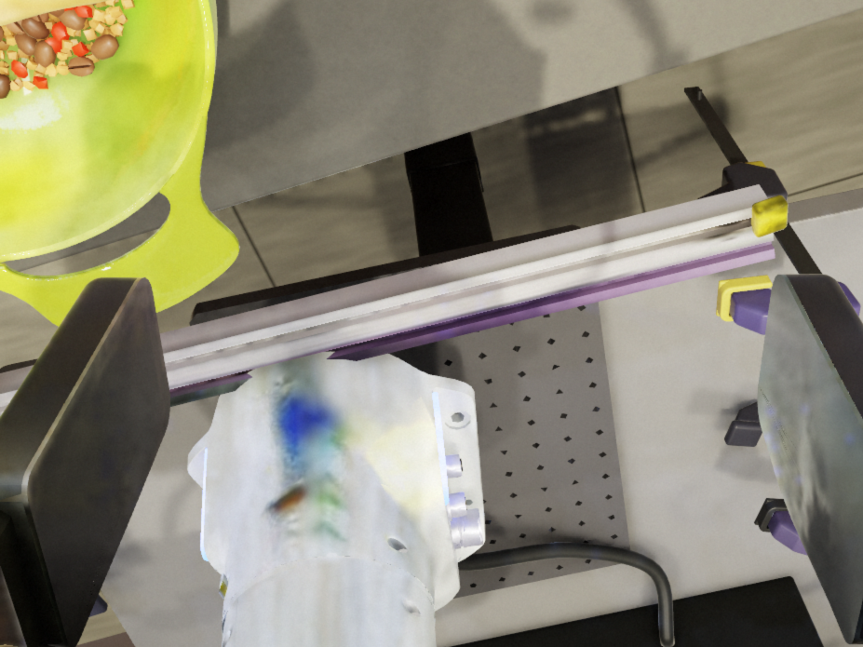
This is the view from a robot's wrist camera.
Can you tell me the distance from the gripper's fingers to the beans seen at (19, 34)? Tell me briefly. -> Something like 330 millimeters.
Are my fingertips within 600 millimeters of the spot at pixel (416, 114)? Write 1 for yes and 0 for no. -> 1
How far does the spot at pixel (214, 101) lie from the point of view of this shot? Tell me briefly. -> Close to 435 millimeters.
Give me the depth of the spot at pixel (352, 15). Answer in a sentence. -> The camera is 420 millimeters from the spot at pixel (352, 15).
